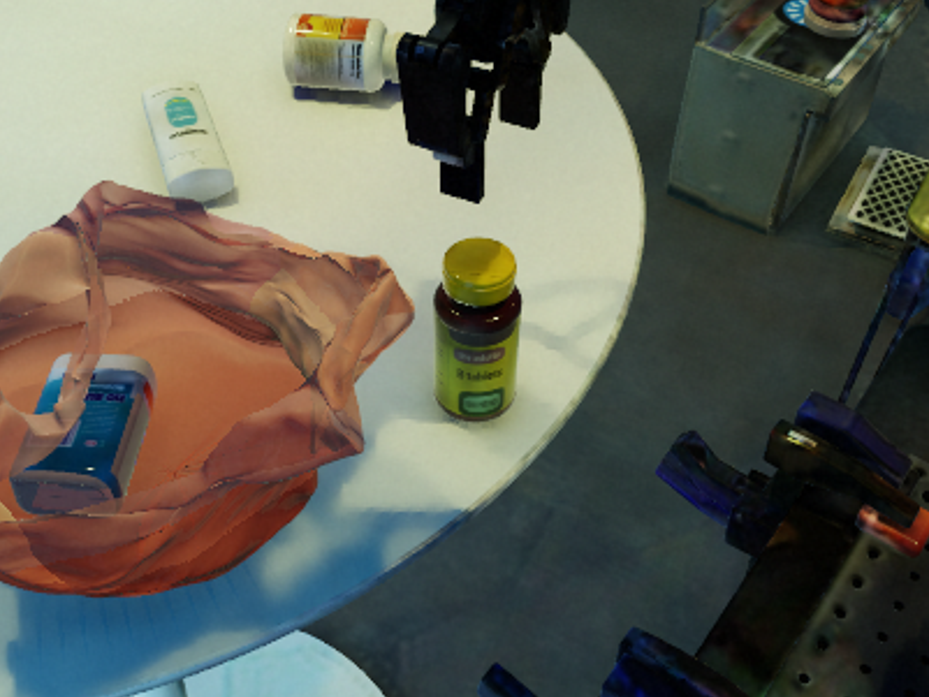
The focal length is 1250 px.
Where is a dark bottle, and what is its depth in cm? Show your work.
Position in the image: (459, 371)
Edge pixels: (433, 352), (518, 355)
Size in pixels = sqrt((518 - 433)**2 + (355 - 352)**2) = 85 px
Real size ~ 4.8 cm
Depth = focal length * real size / size in pixels = 1250 * 4.8 / 85 = 70.6 cm
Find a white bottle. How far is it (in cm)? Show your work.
Position in the image: (165, 112)
Edge pixels: (150, 129), (208, 112)
Size in pixels = sqrt((208 - 150)**2 + (129 - 112)**2) = 60 px
Real size ~ 4.4 cm
Depth = focal length * real size / size in pixels = 1250 * 4.4 / 60 = 91.7 cm
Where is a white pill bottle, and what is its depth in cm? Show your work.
Position in the image: (309, 47)
Edge pixels: (283, 48), (391, 56)
Size in pixels = sqrt((391 - 283)**2 + (56 - 48)**2) = 108 px
Real size ~ 8.3 cm
Depth = focal length * real size / size in pixels = 1250 * 8.3 / 108 = 96.1 cm
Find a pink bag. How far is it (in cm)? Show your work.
Position in the image: (311, 336)
Edge pixels: (106, 596), (219, 217)
Size in pixels = sqrt((219 - 106)**2 + (596 - 217)**2) = 395 px
Real size ~ 20.2 cm
Depth = focal length * real size / size in pixels = 1250 * 20.2 / 395 = 63.9 cm
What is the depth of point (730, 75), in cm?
237.0
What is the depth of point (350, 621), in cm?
184.9
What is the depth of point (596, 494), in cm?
203.3
